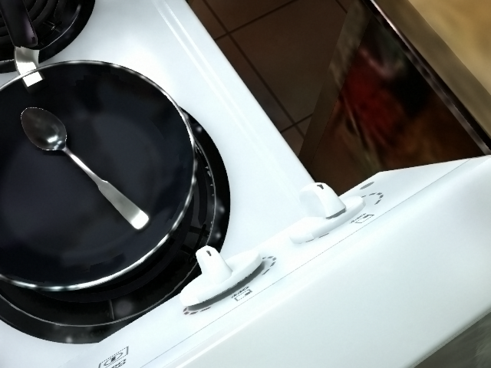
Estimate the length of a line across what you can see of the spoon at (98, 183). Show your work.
Actual size ≈ 15.6 cm
Endpoints: (24, 109), (142, 227)
Size in pixels = √((142 − 24)² + (227 − 109)²) = 167 px
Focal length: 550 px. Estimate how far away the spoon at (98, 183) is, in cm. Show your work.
Depth = focal length × actual size / size in pixels = 550 × 15.6 / 167 = 51.4 cm
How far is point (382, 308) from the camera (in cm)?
23.4
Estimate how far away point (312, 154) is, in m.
1.27
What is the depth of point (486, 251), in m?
0.24
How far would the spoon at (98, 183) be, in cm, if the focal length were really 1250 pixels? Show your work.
Depth = focal length × actual size / size in pixels = 1250 × 15.6 / 167 = 116.8 cm
